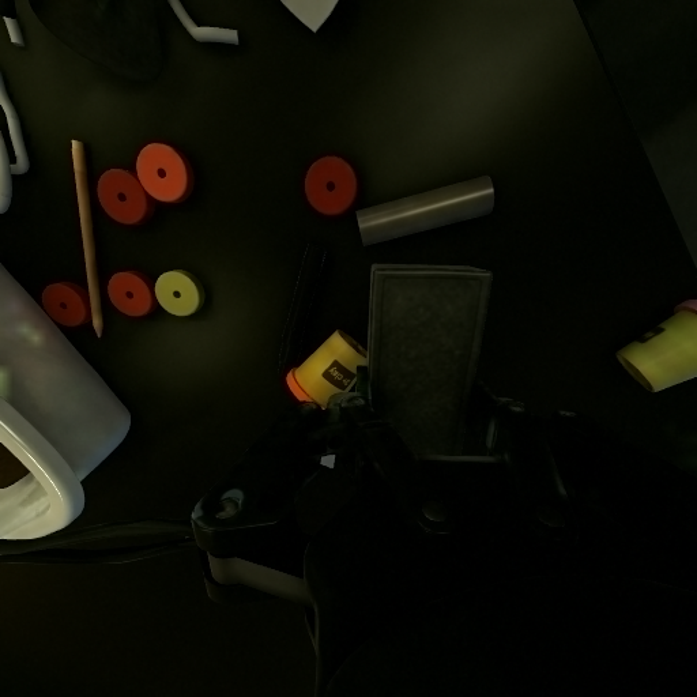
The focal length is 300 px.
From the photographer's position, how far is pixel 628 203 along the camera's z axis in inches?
8.46

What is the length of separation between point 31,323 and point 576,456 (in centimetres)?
36.9

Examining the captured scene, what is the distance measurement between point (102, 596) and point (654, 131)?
1.49 m

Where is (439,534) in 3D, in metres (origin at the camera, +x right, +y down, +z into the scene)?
(0.019, 0.039, 0.064)

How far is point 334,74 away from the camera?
7.78 inches

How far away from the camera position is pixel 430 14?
0.605ft

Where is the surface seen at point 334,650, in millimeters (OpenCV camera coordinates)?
(-2, 49, 50)

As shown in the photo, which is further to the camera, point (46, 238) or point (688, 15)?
point (688, 15)

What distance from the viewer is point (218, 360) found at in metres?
0.28

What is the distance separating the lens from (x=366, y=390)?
0.446ft

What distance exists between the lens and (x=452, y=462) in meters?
0.09

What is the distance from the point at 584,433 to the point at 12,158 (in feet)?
1.29

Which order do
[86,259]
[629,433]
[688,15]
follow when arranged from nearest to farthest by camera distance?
[86,259] < [629,433] < [688,15]

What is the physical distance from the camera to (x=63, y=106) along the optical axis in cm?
21.3

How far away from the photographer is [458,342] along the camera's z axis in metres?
0.14

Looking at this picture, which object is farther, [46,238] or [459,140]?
[46,238]

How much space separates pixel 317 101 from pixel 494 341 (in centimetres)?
22.1
